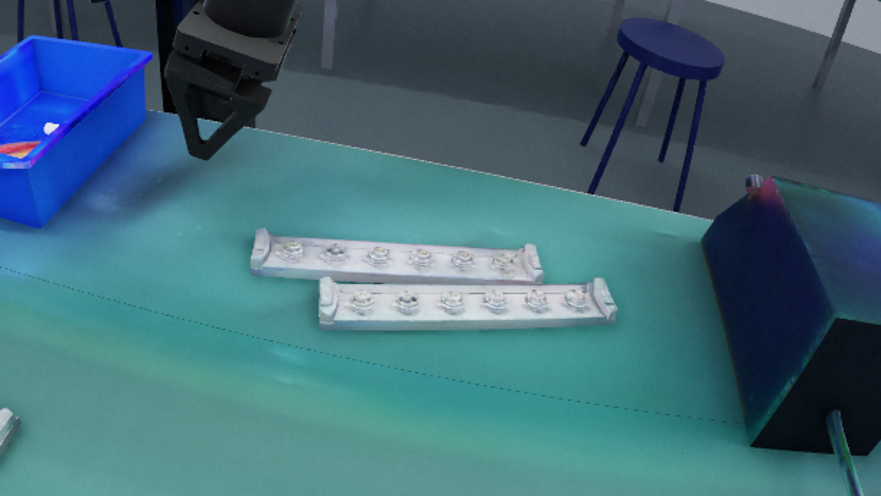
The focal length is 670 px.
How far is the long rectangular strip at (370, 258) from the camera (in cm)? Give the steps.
Actual size ~ 21.6 cm
Edges: (252, 252), (541, 267)
Apparent size = sqrt((541 - 252)**2 + (267 - 252)**2) = 289 px
Distance = focal length * actual size / apparent size = 670 * 21.6 / 289 = 50.1 cm
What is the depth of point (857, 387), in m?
0.335
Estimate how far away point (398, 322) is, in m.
0.445
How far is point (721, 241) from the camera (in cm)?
50.6
